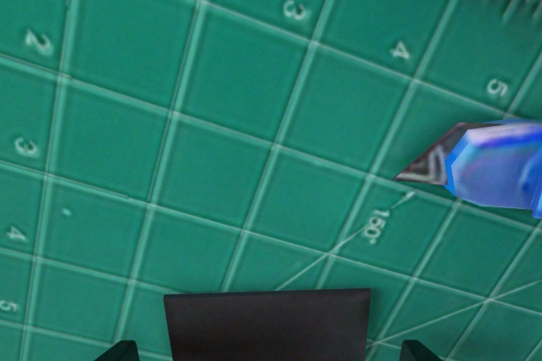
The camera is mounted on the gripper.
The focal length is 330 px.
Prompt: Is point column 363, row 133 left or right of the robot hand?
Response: Compared with the jaws, point column 363, row 133 is off to the right.

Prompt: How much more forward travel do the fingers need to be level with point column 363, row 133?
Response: The forward distance from the fingertips along the gripper's axis to point column 363, row 133 is 0.009 m.

